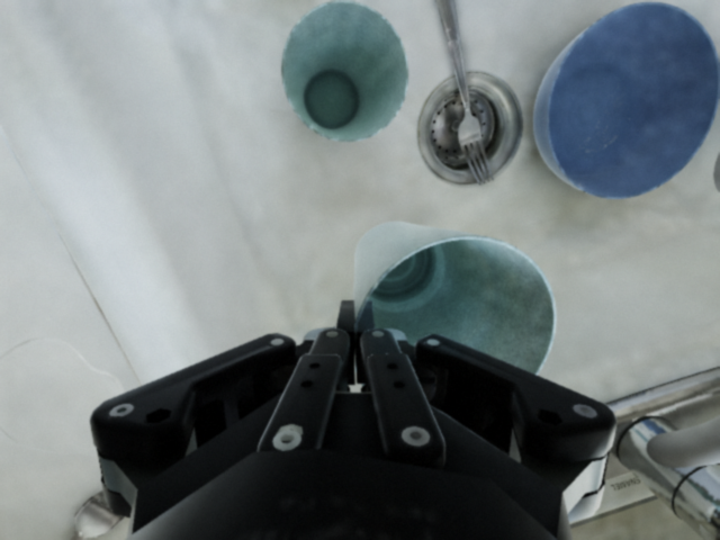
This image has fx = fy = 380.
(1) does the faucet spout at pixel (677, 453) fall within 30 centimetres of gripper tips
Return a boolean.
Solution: True
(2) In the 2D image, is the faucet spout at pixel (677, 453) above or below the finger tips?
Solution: Below.
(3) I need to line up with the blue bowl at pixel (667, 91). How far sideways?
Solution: Right 32.2 centimetres.
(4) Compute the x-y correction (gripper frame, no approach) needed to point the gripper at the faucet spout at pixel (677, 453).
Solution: Right 17.8 centimetres, then down 8.5 centimetres.
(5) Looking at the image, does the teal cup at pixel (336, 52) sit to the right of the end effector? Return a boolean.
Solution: False
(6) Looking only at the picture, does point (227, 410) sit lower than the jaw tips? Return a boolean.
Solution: True.
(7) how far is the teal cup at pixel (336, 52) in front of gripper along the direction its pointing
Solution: Around 20.2 centimetres.
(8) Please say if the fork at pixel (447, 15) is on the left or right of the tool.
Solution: Right.
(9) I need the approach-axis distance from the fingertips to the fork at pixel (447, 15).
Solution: Around 25.8 centimetres.
